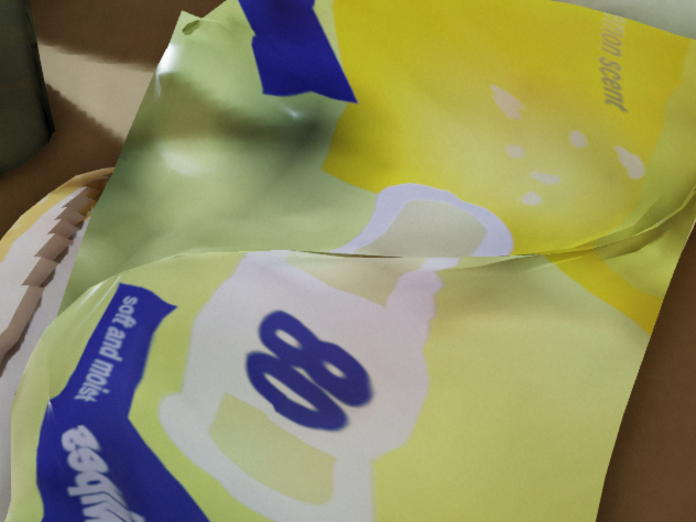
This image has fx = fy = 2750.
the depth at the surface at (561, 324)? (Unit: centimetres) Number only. 58.4
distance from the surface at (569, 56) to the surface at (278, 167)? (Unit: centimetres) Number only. 7.1
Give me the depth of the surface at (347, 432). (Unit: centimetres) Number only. 55.9
